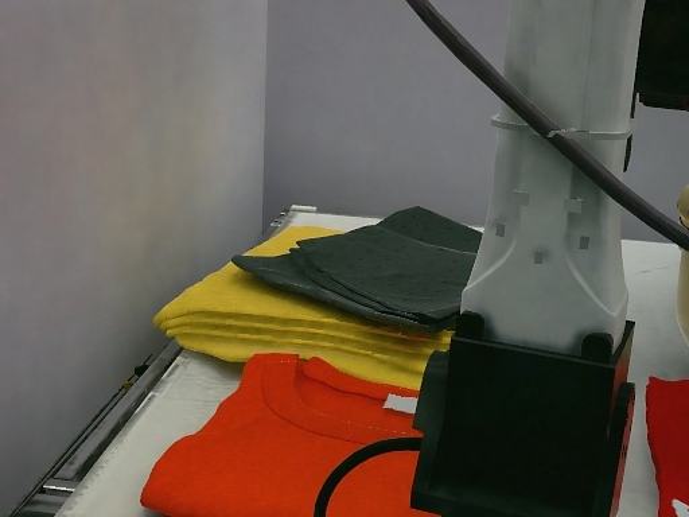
Does the spot at (514, 162) or the spot at (409, 31) sit farther from the camera?
(A) the spot at (409, 31)
(B) the spot at (514, 162)
Answer:
(A) the spot at (409, 31)
distance camera the dark folded cloth near (404, 267)
(A) 160.3 centimetres
(B) 272.4 centimetres
(C) 94.3 centimetres
Answer:
(C) 94.3 centimetres
How far apart, point to point, are the spot at (456, 471) and the dark folded cloth near (404, 267)?
(A) 89.7 centimetres
(B) 44.7 centimetres
(C) 63.3 centimetres
(D) 31.5 centimetres
Answer:
(B) 44.7 centimetres
